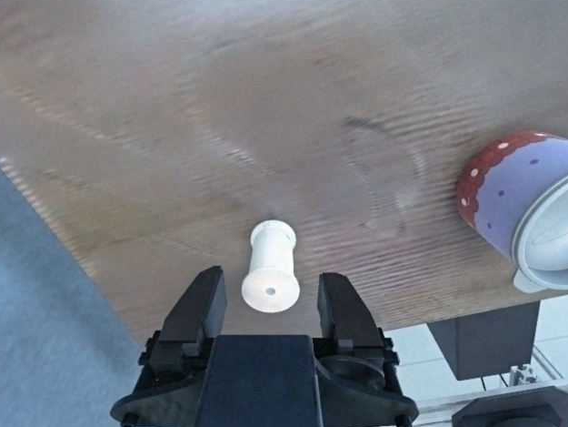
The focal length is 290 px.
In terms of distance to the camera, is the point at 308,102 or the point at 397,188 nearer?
the point at 308,102

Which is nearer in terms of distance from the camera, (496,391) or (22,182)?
(22,182)

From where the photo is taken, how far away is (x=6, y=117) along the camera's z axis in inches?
6.21

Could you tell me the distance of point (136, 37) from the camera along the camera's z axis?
14.0 centimetres

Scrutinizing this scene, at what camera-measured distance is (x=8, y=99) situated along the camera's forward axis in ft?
0.50

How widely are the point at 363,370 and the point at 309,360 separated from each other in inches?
1.37

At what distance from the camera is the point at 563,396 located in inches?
11.42

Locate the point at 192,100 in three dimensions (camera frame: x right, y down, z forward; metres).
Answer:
(-0.049, -0.061, 0.154)

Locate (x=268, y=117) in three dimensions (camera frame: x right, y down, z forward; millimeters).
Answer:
(-9, -53, 158)

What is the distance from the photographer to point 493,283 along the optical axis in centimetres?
21.5

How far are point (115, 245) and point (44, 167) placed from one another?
0.203 ft

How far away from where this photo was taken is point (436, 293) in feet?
0.72

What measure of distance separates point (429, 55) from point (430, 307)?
0.18 meters

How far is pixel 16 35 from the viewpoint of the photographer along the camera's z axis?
0.459 feet

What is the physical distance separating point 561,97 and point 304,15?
0.14m

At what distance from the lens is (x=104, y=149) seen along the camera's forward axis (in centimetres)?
16.6

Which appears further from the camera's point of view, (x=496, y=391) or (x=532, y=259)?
(x=496, y=391)
